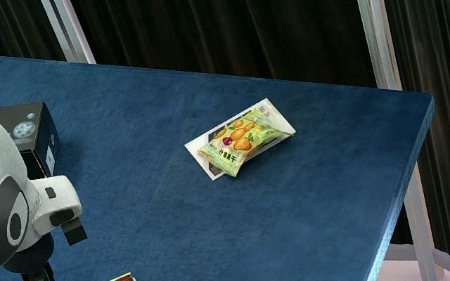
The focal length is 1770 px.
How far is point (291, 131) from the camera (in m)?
2.504
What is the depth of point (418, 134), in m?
2.449
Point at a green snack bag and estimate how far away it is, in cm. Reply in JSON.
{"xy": [221, 153], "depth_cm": 248.8}
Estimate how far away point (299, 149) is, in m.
2.481
